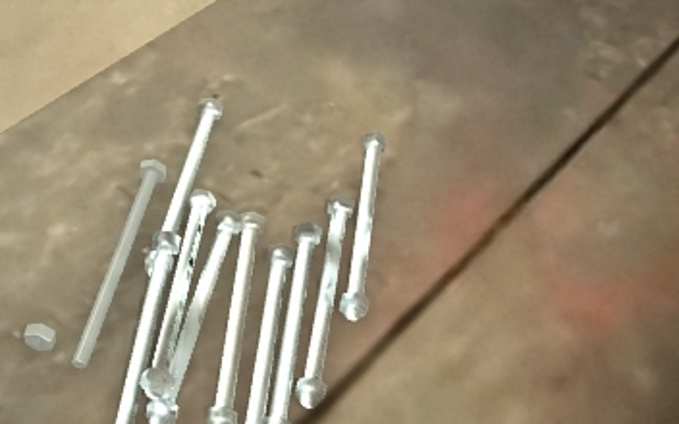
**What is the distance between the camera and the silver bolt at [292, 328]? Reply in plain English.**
I'd say 32.2 centimeters.

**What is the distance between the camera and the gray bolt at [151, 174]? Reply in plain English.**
I'd say 35.0 centimeters.

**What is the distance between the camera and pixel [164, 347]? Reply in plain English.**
I'd say 30.2 centimeters.

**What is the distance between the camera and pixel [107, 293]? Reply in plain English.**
I'd say 31.8 centimeters.

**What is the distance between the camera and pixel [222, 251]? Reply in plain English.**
I'd say 33.7 centimeters.

